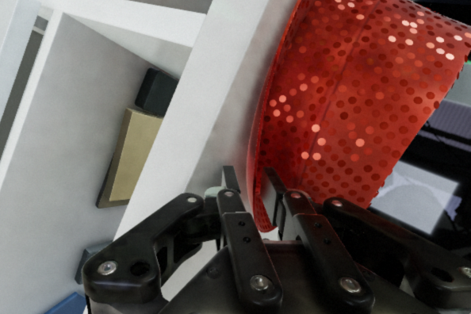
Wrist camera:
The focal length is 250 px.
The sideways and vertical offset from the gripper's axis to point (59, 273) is 9.6 in left and 8.3 in down.
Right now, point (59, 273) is 13.7 in from the gripper tips.
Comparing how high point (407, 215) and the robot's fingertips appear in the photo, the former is lower.
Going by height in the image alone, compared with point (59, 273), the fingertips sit higher.
